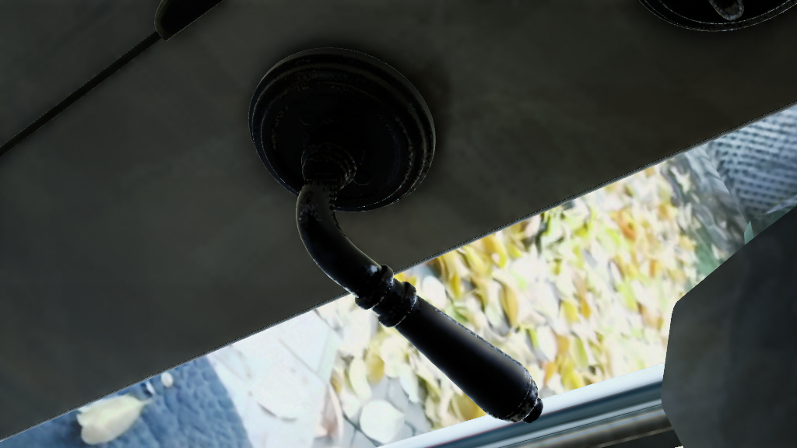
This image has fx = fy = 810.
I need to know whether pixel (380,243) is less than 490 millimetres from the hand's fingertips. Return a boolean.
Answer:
true
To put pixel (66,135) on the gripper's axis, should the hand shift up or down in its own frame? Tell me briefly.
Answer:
Shift down.
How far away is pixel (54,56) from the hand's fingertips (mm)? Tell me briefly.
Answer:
Pixel (54,56) is located 254 millimetres from the end effector's fingertips.
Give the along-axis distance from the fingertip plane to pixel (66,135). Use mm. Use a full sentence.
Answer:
Measured along the approach axis, the fingertips are short of pixel (66,135) by 240 millimetres.
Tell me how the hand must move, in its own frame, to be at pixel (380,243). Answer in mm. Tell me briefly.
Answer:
You'd move 2 millimetres right, 85 millimetres down and 233 millimetres forward.
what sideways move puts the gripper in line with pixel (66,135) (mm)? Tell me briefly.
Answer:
Measured left/right from the fingertips, pixel (66,135) sits 122 millimetres left.
